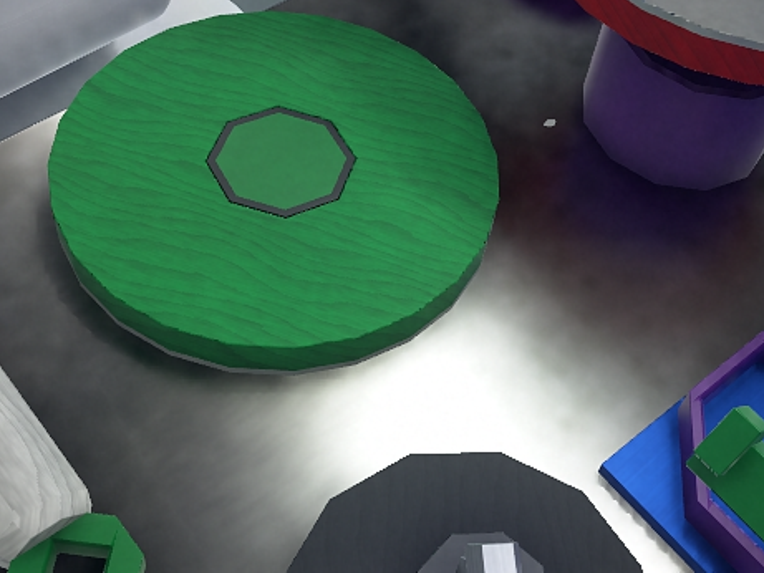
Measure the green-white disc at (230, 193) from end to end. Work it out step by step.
Real span ~ 13.7 cm
Edge pixels: (50, 193), (498, 193)
Apparent span = 498 - 50 = 448 px
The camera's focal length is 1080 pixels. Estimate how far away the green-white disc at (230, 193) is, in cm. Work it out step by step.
Distance = focal length * real span / apparent span = 1080 * 13.7 / 448 = 33.0 cm
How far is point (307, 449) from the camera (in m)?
0.31
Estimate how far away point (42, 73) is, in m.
0.82
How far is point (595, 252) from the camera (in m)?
0.36
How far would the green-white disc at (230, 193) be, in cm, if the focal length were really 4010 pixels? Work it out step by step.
Distance = focal length * real span / apparent span = 4010 * 13.7 / 448 = 122.6 cm
